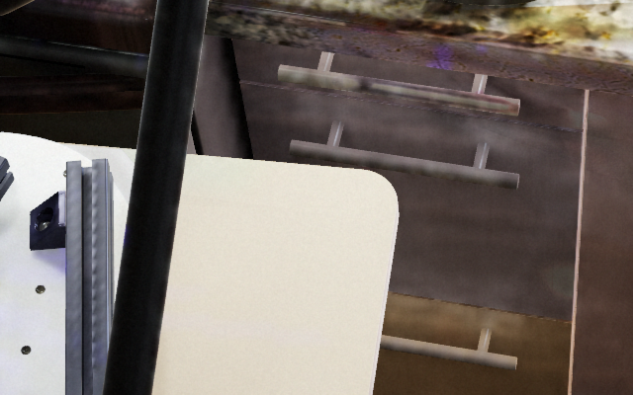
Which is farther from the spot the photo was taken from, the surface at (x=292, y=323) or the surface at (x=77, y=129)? the surface at (x=77, y=129)
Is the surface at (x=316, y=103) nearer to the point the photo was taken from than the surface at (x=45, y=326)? no
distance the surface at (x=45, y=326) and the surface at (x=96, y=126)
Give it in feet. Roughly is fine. 1 ft
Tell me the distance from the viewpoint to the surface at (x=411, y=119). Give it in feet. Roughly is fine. 5 ft
